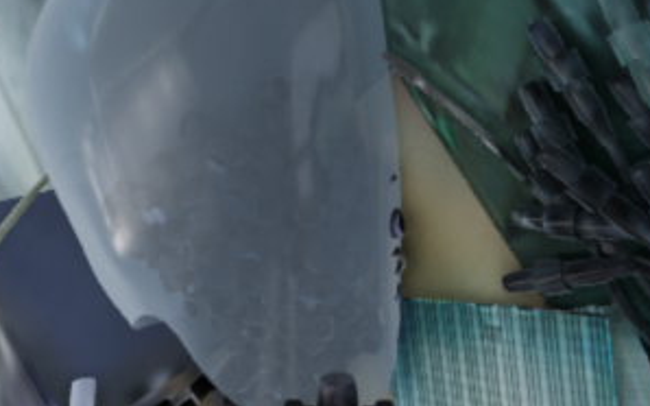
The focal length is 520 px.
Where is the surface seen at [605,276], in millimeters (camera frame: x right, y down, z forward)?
(112, 28, 213)

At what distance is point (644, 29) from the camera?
0.574ft

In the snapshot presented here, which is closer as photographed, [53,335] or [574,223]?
[574,223]

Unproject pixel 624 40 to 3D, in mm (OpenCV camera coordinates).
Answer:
(107, -58, 178)

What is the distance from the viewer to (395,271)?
27.7 cm

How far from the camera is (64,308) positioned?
0.318 meters

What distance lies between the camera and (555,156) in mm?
203

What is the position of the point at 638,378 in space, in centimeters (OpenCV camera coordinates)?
(13.1, 7.1, 22.8)

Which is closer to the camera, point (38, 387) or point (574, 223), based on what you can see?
point (574, 223)

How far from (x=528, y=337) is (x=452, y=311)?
37 mm

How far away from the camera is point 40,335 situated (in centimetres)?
30.2

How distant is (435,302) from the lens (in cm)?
27.5

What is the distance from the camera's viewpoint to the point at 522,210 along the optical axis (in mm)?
230

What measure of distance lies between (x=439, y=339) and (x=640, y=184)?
130mm

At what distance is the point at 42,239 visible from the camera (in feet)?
1.123

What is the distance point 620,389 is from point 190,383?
0.250 meters

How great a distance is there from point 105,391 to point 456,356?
185 mm

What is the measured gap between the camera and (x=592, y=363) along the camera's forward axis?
0.767 feet

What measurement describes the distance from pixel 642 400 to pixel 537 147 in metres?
0.113

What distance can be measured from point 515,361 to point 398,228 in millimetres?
81
